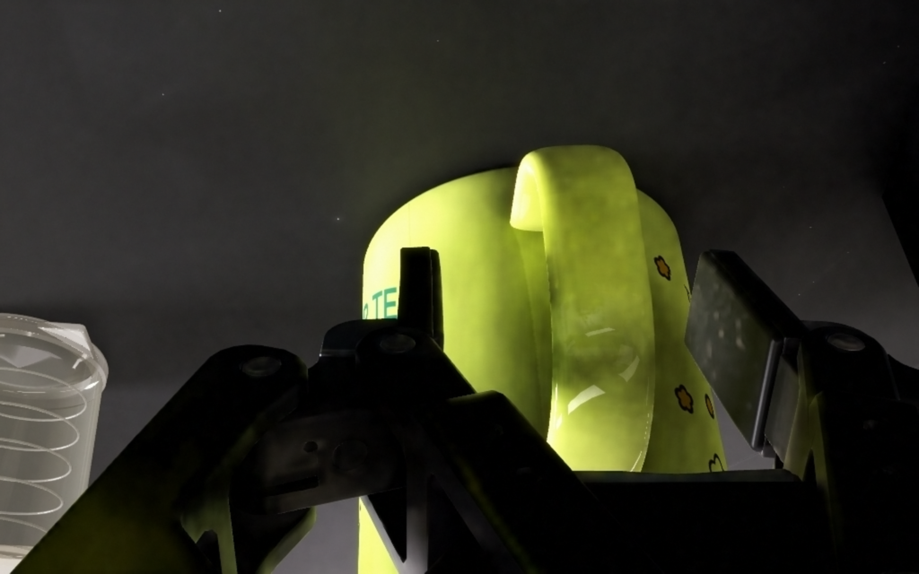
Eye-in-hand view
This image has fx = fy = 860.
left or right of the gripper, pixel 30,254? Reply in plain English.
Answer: Hmm, left.
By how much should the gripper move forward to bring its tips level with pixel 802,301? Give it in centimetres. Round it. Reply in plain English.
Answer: 7 centimetres along the approach axis.
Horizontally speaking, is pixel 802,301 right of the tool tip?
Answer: yes
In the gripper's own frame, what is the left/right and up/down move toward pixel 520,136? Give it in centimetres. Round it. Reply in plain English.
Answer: Move the gripper 0 centimetres to the left and 2 centimetres up.
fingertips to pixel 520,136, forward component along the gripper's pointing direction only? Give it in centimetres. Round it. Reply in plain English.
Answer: Around 3 centimetres forward.
